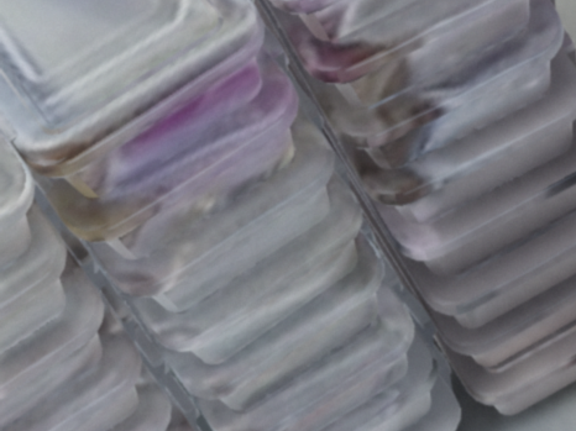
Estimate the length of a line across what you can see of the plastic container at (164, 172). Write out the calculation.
Actual span ≈ 6.8 cm
Edge pixels: (75, 235), (292, 83)
Span in the image = √((292 - 75)² + (235 - 83)²) = 265 px
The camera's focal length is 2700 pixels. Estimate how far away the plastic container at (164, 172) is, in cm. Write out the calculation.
Depth = focal length × actual span / span in the image = 2700 × 6.8 / 265 = 69.3 cm
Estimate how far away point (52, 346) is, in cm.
70.8
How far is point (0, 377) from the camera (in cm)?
70.6
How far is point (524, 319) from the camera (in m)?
0.832
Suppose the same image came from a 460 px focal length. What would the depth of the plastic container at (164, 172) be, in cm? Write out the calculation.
Depth = focal length × actual span / span in the image = 460 × 6.8 / 265 = 11.8 cm
